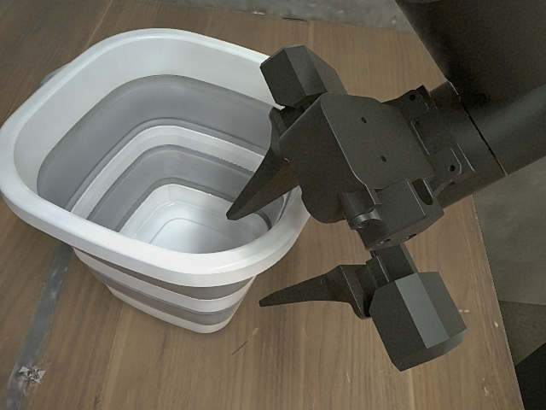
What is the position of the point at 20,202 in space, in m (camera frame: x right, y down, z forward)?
(-0.166, -0.002, 0.329)

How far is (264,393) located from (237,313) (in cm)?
8.5

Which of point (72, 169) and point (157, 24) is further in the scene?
point (157, 24)

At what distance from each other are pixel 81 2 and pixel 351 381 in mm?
738

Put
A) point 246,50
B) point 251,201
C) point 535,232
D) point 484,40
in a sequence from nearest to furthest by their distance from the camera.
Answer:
point 484,40
point 251,201
point 246,50
point 535,232

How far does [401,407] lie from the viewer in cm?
47.1

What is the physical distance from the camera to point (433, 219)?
7.91 inches

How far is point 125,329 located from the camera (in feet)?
1.615

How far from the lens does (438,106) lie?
239mm

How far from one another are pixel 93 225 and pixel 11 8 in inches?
26.20

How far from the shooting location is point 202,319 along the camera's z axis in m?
0.445

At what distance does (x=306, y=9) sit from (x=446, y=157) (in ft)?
2.310

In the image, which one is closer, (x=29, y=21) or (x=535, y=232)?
(x=29, y=21)

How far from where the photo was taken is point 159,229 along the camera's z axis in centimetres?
56.6

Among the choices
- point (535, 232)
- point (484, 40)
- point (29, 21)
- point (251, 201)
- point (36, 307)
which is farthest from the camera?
point (535, 232)

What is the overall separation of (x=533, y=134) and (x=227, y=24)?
70.2 centimetres

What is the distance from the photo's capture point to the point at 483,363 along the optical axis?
506 mm

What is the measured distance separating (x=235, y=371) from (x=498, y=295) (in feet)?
4.209

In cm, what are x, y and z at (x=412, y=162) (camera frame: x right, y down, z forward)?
(6.3, -1.9, 22.5)

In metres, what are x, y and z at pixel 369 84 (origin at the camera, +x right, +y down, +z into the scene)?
(0.150, -0.187, 0.776)

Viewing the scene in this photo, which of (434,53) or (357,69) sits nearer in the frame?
(434,53)

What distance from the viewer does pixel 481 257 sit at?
23.17 inches

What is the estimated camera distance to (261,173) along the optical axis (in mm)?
304
